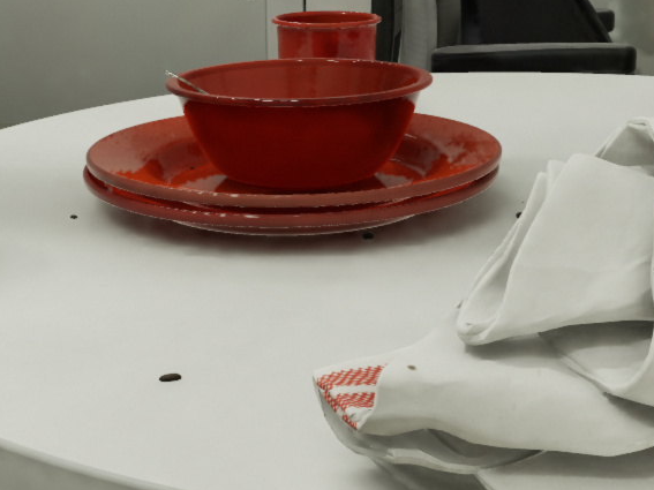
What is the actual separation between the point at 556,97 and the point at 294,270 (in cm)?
53.5

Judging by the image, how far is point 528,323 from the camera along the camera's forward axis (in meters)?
0.408

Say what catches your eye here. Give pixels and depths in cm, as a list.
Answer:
- tea towel (564,338): 42.2 cm
- red bowl (360,112): 74.1 cm

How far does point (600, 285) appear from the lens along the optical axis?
1.351ft

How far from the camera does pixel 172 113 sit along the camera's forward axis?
1.090 metres

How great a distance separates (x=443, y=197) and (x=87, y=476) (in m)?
0.314

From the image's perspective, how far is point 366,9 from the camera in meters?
2.205

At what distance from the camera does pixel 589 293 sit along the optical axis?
0.411 meters

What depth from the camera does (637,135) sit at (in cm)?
44.4

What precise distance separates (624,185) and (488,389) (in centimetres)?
8.7

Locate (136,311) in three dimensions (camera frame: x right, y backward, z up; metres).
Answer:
(-0.090, -0.620, -0.031)

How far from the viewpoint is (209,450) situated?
478 millimetres

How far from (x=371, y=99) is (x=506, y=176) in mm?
165

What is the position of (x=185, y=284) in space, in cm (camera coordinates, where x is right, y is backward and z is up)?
(-7.1, -65.8, -1.9)

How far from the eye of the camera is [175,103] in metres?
1.136
